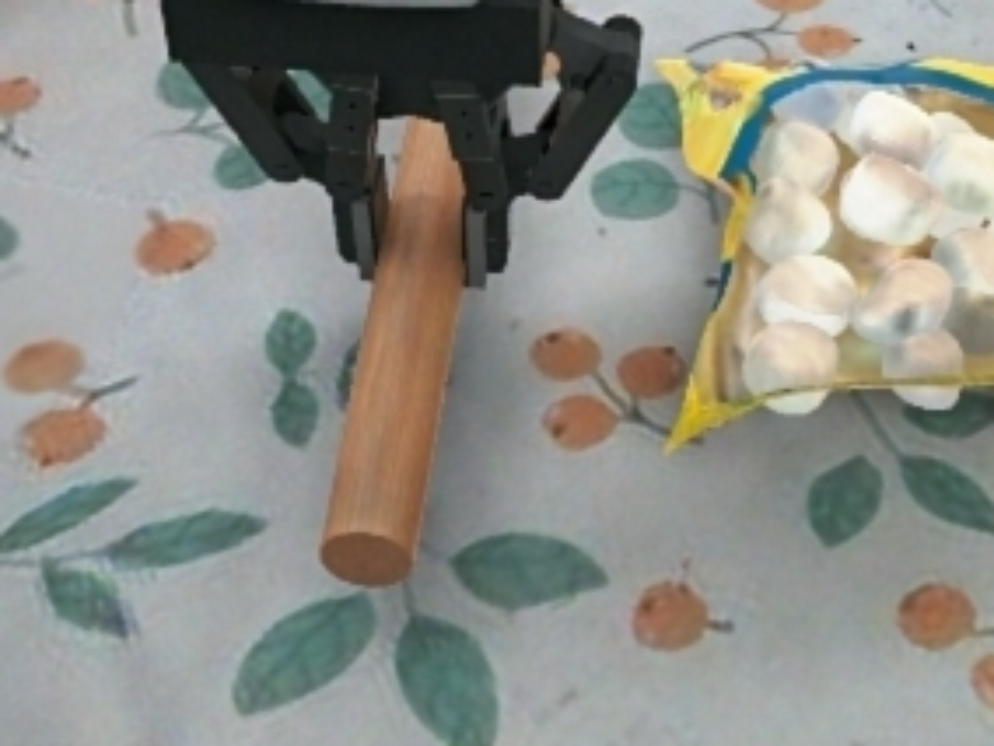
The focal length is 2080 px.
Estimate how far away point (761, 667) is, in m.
0.594
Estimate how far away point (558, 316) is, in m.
0.684
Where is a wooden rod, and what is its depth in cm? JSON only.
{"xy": [407, 299], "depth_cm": 62.3}
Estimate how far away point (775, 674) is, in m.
0.593
